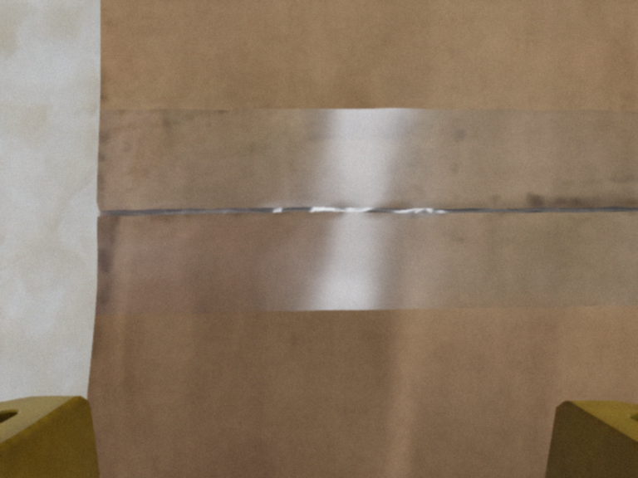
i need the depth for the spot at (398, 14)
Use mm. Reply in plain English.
It's 141 millimeters away.
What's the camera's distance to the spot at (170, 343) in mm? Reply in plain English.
134 millimeters or so.
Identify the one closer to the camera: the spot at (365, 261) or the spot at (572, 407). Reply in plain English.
the spot at (572, 407)
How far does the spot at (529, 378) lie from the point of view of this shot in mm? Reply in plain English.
The spot at (529, 378) sits about 135 millimeters away.
